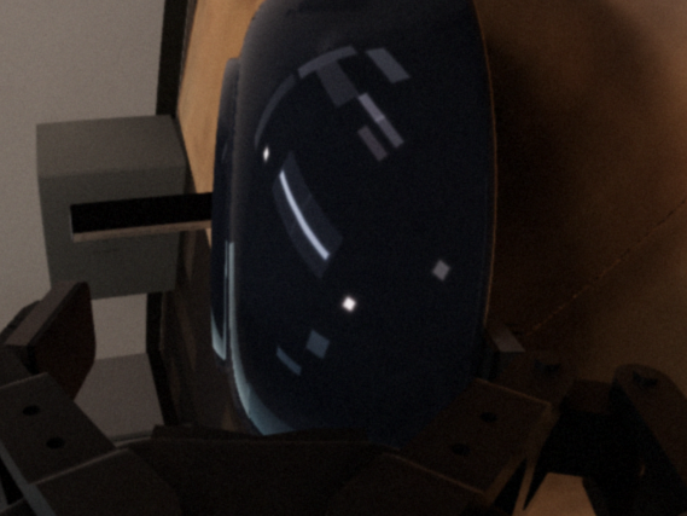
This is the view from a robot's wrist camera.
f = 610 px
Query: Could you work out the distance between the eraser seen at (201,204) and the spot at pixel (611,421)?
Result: Roughly 42.0 cm
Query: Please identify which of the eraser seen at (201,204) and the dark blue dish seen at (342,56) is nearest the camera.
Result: The dark blue dish
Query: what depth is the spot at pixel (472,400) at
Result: Roughly 8.3 cm
